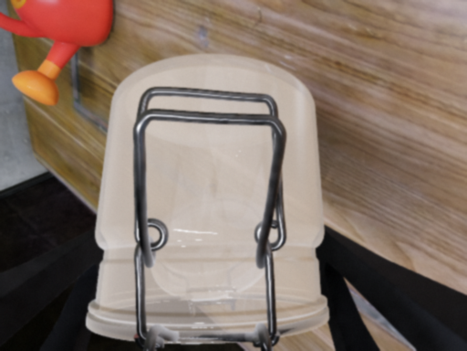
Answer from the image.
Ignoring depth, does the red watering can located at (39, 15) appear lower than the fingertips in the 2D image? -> no
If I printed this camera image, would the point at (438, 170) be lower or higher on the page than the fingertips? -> higher
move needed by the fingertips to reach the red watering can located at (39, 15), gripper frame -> 22.0 cm left, 7.6 cm up, 33.5 cm forward
